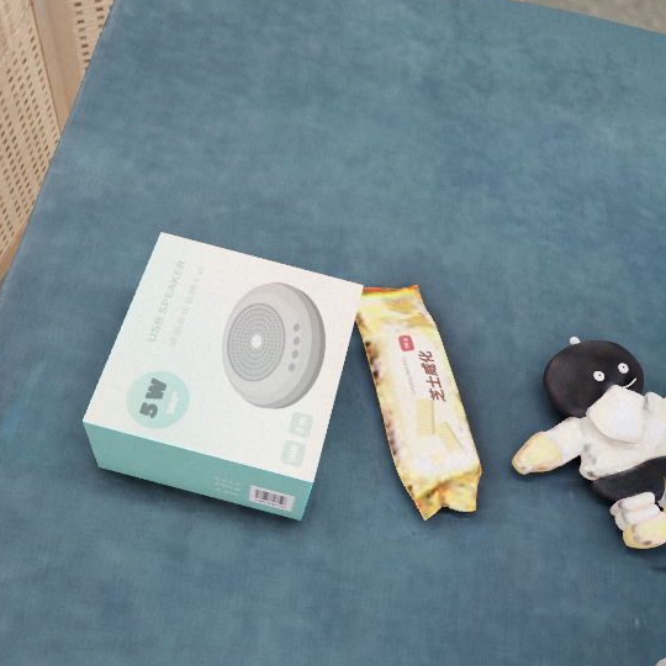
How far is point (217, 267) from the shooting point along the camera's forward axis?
64.2 centimetres

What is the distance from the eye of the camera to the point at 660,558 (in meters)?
0.679

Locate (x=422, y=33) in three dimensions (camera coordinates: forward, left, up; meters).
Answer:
(0.921, -0.098, 0.329)

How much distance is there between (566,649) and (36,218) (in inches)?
22.34

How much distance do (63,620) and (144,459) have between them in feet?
0.412

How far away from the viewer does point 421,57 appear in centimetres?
90.4

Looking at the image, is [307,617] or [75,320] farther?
[75,320]

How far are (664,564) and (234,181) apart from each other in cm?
50.2

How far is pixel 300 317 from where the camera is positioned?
631 mm

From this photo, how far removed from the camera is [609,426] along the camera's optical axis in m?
0.663

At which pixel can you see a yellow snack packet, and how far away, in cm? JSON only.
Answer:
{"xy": [405, 360], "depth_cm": 69.7}

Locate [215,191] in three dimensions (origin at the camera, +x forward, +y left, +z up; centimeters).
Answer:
(78.8, 11.0, 13.2)

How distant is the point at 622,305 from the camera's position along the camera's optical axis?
788mm

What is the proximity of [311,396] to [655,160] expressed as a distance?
19.81 inches

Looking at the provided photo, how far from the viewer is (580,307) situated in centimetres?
78.1

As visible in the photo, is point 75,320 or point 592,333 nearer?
point 75,320

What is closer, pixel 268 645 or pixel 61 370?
pixel 268 645

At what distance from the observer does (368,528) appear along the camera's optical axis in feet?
2.163
